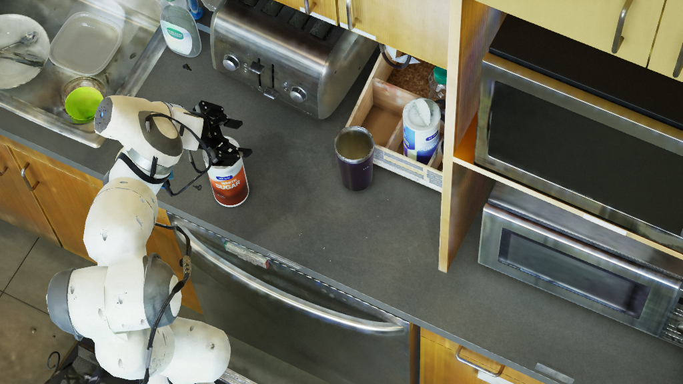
what depth is the translucent lid seen at x=97, y=46 at
Roughly is fine.
Answer: 3.4 m
Is the purple tumbler seen at x=357, y=165 out past 7 m from the camera?
Answer: No
Compared with the spot at pixel x=311, y=305, is the spot at pixel x=2, y=217 closer to the camera?
Answer: No
Work out how far the spot at pixel x=675, y=133 is from the camera's viewpoint. Roughly is fine.
Answer: 2.1 m
How distant is the spot at pixel x=534, y=38 from the spot at pixel x=311, y=305? Roughly is fine.
Answer: 1.0 m
What's the z-distance of the spot at pixel x=534, y=38 from the camera? Roughly is fine.
Answer: 2.2 m
Find how much deeper the spot at pixel x=173, y=383 is than the spot at pixel x=637, y=15 in this image. Roughly is fine.
Answer: 0.8 m
